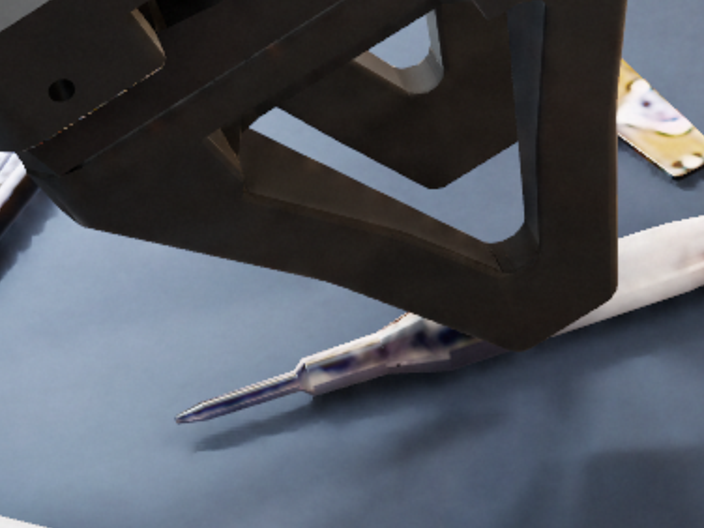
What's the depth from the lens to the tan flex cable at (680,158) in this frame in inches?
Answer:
16.1 inches
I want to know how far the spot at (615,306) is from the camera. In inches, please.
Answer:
15.2 inches
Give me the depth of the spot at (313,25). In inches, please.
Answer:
12.0 inches
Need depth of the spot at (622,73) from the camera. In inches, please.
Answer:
16.6 inches
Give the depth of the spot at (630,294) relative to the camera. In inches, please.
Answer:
15.1 inches
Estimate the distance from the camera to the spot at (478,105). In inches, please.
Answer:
15.3 inches
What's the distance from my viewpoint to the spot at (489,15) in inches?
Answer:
12.4 inches
